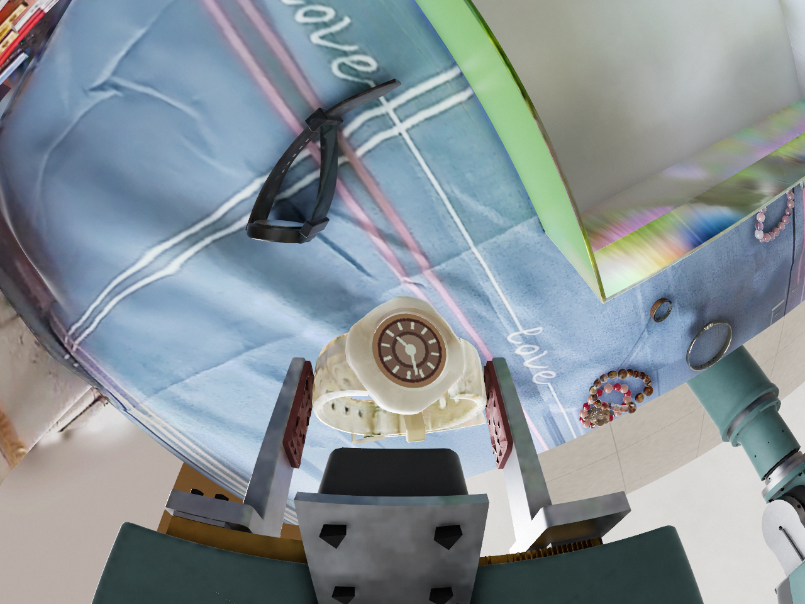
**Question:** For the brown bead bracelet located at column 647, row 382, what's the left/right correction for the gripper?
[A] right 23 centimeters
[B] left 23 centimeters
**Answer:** [A]

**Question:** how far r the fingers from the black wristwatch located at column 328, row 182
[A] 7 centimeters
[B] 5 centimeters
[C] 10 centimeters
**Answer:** [C]

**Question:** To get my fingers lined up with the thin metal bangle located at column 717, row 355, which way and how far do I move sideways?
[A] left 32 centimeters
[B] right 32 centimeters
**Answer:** [B]

